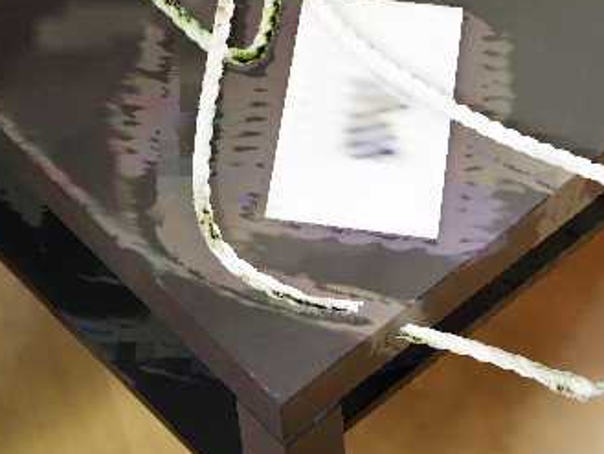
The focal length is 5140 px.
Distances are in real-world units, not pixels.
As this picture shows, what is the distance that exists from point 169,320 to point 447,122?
228 millimetres

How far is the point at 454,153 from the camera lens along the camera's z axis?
11.208 ft

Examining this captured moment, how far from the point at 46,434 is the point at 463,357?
1.036 ft

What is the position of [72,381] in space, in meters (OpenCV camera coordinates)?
(-0.171, 0.115, 3.841)

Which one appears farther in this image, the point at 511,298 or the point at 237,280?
the point at 511,298

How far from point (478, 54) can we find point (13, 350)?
0.560m

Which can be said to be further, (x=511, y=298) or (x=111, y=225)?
(x=511, y=298)

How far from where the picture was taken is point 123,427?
150.34 inches

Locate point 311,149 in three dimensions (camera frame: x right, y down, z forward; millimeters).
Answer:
(6, -51, 3418)

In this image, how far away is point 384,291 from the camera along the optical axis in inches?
132.30

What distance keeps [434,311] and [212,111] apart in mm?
202

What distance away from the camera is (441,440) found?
380.3 centimetres

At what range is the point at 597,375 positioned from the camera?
3.827 metres

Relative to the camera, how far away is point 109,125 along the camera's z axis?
3437 mm

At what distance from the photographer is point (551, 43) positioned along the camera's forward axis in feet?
11.356

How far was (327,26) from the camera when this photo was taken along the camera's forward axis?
3470 millimetres

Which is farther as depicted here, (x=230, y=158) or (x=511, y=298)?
(x=511, y=298)
